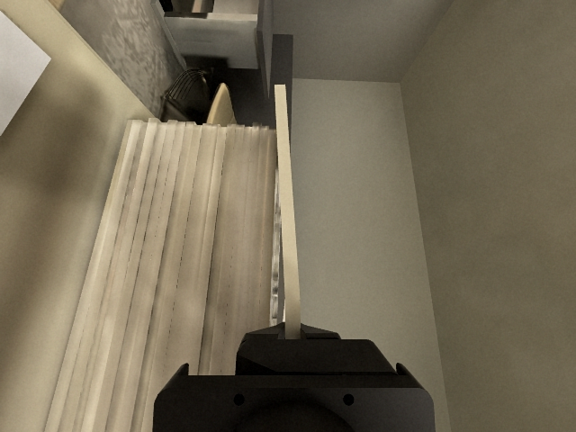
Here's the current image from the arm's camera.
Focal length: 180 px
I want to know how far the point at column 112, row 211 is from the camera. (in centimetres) I'd say 19.5cm.
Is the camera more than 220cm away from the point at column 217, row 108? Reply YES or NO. NO.
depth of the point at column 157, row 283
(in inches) Somewhere near 7.1in.
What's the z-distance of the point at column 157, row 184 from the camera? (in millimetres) About 204mm from the camera.
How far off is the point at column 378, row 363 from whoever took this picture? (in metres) Roughly 0.077m from the viewpoint.
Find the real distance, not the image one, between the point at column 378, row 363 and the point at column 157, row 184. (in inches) Around 9.7in, point to point.
